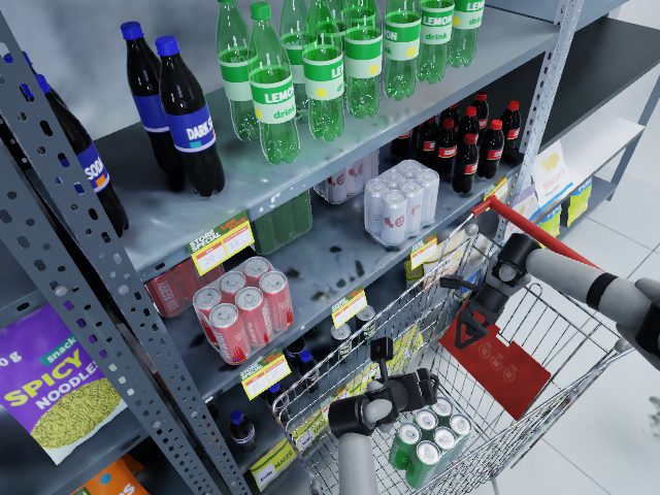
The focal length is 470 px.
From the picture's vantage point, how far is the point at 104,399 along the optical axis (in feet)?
2.663

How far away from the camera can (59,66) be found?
31.82 inches

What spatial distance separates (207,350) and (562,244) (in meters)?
0.801

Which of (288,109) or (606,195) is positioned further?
(606,195)

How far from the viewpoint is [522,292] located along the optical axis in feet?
7.053

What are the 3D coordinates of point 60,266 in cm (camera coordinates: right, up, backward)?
(-34.2, -2.4, -59.5)

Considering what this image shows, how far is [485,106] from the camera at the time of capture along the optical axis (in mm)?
1356

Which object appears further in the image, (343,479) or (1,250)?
(343,479)

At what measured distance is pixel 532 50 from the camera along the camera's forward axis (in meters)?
1.076

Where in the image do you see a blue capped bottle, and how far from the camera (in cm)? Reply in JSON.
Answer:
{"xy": [243, 432], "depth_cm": 111.8}

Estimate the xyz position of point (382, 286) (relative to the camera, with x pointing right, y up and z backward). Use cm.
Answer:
(17.5, -13.0, -157.3)

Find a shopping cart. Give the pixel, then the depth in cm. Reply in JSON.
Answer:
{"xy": [497, 373], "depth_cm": 114.3}

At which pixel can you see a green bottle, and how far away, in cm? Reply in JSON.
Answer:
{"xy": [364, 25], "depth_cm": 76.0}

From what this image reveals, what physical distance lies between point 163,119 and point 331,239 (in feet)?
1.902

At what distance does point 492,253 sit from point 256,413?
0.961m

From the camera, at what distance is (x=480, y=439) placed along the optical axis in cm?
169.0

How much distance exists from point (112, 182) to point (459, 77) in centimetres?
71.2

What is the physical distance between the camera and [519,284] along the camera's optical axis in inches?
36.17

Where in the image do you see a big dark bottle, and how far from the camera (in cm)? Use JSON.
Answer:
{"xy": [203, 171], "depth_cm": 70.3}

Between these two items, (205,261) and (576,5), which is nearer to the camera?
(205,261)

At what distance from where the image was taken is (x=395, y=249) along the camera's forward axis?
1162 millimetres
